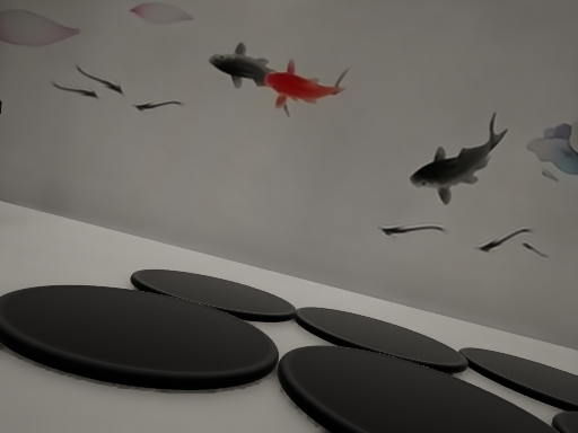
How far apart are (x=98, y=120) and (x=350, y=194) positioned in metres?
0.371

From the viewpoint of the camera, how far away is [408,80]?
56.3cm

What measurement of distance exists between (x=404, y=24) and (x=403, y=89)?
92 millimetres

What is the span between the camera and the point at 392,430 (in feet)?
0.410

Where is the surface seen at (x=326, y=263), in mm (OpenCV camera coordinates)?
(50, 62, 555)

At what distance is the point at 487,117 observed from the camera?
0.548 m

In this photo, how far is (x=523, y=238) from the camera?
532 mm

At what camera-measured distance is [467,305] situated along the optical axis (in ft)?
1.747

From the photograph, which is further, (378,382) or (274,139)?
(274,139)

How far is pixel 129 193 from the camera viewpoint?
58.6 cm

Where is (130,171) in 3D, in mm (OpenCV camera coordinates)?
(-223, -63, 588)

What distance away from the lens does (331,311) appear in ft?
1.023

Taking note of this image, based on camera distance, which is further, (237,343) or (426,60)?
(426,60)

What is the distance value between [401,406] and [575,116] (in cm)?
54.6

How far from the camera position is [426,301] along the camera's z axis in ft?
1.766

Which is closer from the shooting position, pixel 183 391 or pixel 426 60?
pixel 183 391

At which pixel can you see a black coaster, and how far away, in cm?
(167, 348), 14.7 cm

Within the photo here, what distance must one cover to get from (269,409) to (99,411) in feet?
0.162
